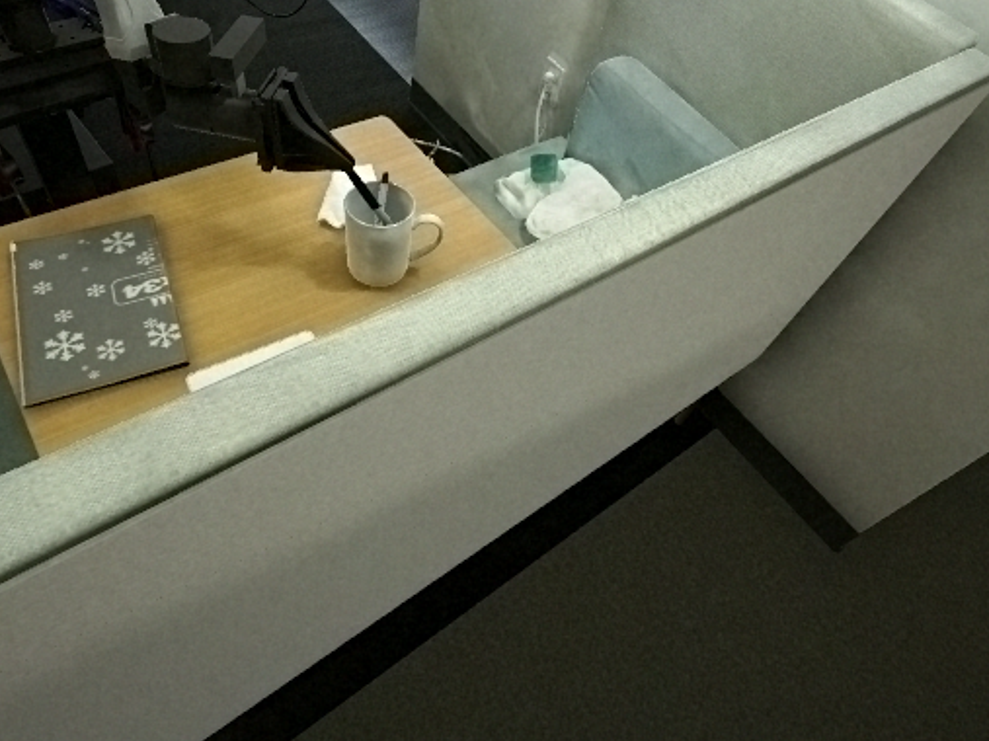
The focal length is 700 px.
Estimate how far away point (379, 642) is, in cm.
136.9
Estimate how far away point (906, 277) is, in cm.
127.4
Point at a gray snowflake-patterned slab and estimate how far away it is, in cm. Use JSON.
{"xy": [98, 301], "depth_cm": 86.0}
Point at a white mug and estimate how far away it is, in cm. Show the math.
Location: (365, 256)
Edges: (345, 237), (444, 229)
Span in the image = √((444 − 345)² + (237 − 229)²) = 99 px
Real span ≈ 12.8 cm
Distance = focal length × real span / span in the image = 700 × 12.8 / 99 = 90.5 cm
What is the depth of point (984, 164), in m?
1.102
